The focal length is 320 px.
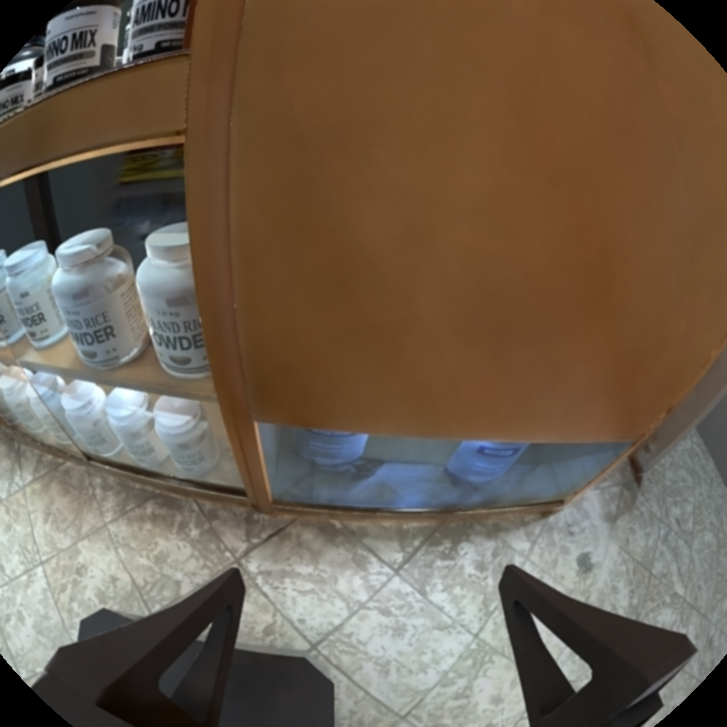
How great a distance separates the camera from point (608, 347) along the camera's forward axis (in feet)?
1.36

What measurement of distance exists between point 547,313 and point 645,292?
18.4cm

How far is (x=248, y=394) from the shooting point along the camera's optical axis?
47.3cm

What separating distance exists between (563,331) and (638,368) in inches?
9.79

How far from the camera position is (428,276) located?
0.34m

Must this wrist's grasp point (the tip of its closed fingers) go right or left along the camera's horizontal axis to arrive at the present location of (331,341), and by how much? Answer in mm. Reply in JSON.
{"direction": "left", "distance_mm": 44}

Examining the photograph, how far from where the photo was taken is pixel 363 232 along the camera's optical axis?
0.31m

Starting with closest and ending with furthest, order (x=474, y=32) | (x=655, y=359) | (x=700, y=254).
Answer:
(x=474, y=32) < (x=700, y=254) < (x=655, y=359)

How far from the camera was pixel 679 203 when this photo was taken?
0.24 metres

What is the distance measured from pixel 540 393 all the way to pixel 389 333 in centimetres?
29.5

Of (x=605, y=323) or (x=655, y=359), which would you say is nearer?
(x=605, y=323)

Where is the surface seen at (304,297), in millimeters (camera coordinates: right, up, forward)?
(-68, 76, 359)

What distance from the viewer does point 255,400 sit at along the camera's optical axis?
48.3cm

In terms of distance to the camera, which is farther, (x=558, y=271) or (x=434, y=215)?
(x=558, y=271)

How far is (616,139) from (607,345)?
1.039ft

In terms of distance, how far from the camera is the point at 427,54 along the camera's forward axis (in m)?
0.18

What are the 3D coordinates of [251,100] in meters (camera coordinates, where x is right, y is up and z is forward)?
(-0.101, 0.237, 0.208)

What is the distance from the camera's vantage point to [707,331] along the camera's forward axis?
384 millimetres

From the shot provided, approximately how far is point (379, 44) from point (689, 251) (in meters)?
0.50

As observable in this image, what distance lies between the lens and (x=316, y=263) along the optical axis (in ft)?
1.08

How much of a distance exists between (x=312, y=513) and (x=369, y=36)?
1.00 metres

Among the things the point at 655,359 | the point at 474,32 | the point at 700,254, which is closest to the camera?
the point at 474,32

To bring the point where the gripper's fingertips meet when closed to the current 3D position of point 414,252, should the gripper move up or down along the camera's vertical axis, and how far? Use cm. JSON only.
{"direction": "up", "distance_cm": 19.9}

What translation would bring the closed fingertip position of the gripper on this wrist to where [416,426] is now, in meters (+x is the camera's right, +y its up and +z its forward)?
(0.086, -0.025, 0.436)

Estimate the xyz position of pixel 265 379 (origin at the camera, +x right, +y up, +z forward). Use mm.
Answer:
(-142, -23, 450)

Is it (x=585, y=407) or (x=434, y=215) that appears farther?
(x=585, y=407)

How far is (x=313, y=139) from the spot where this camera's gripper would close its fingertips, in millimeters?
323
